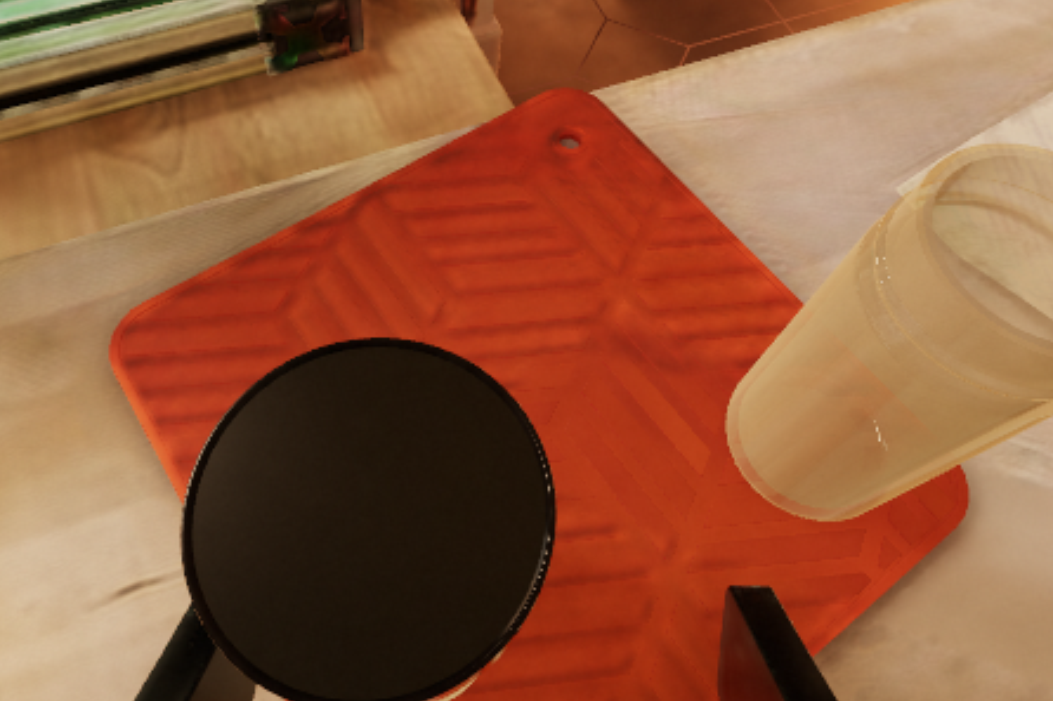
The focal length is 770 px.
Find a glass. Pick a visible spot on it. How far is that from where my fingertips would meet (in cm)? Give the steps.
Where the fingertips would meet: pixel (484, 596), depth ≈ 13.6 cm
Glass: pixel (936, 303), depth ≈ 12.9 cm
Ahead = object depth - fingertip depth = 12.9 - 13.6 = -0.7 cm
Right of the fingertips ≈ 7.6 cm
Down from the fingertips ≈ -5.2 cm
Total distance = sqrt(ahead^2 + right^2 + down^2) = sqrt((-0.7)^2 + 7.6^2 + (-5.2)^2) = 9.2 cm
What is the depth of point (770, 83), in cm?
29.4
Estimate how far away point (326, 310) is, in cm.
23.6
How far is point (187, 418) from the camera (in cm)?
21.7
